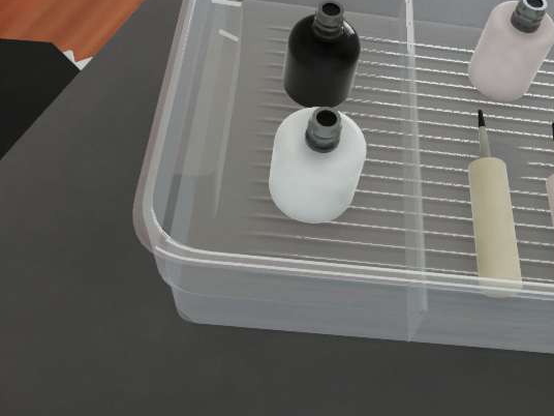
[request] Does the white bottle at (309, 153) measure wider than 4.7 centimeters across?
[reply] No.
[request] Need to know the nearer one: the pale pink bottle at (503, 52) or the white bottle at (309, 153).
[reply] The white bottle.
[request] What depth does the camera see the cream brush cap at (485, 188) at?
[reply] 28.9 centimeters.
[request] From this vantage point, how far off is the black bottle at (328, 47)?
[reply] 29.8 centimeters.
